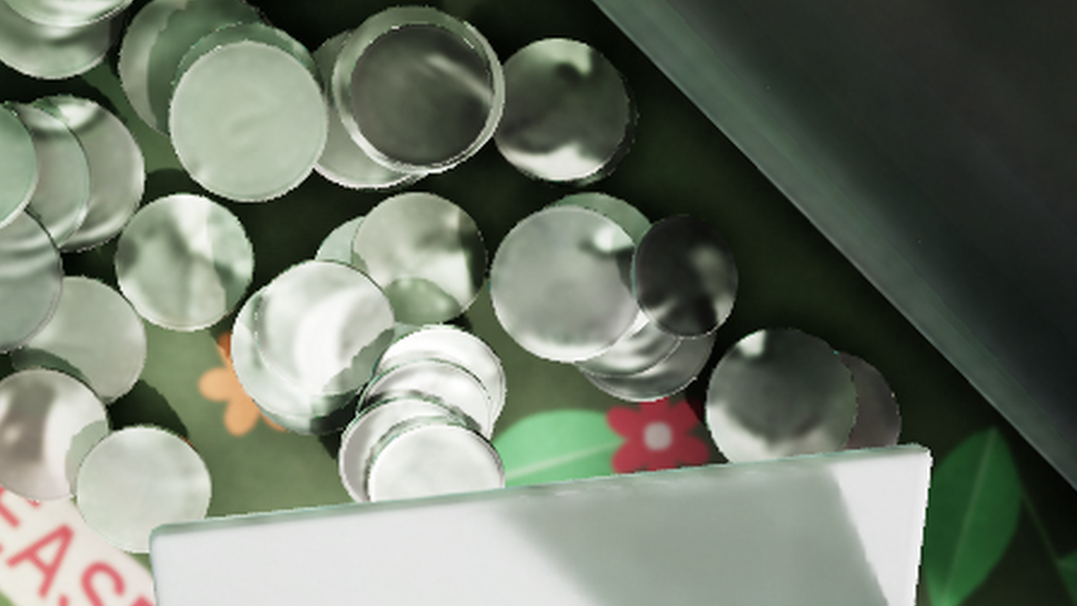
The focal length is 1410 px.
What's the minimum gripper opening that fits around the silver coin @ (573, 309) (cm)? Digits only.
2.3
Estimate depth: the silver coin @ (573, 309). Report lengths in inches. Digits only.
8.8
